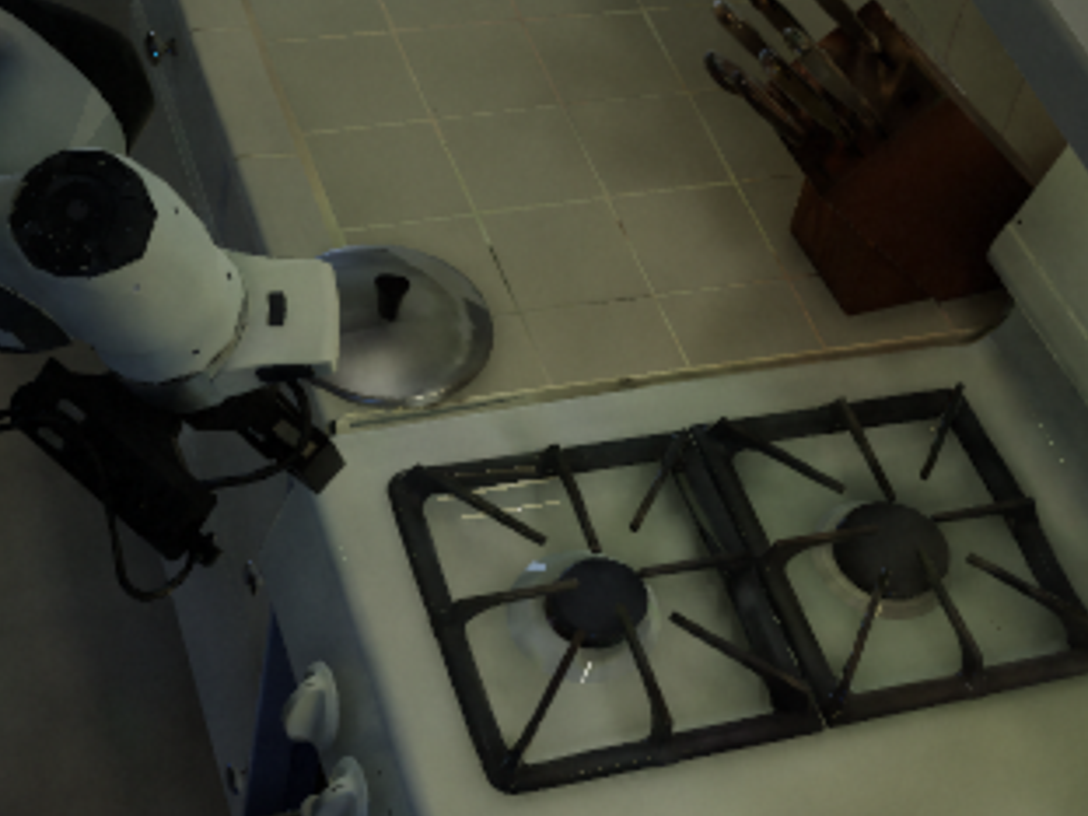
Quick one: depth of the burner grate at (669,744)?
1. 15.2 ft 2. 4.8 ft 3. 8.5 ft
2

I need the width of the burner grate at (669,744).
1. 0.4 ft 2. 0.7 ft
2

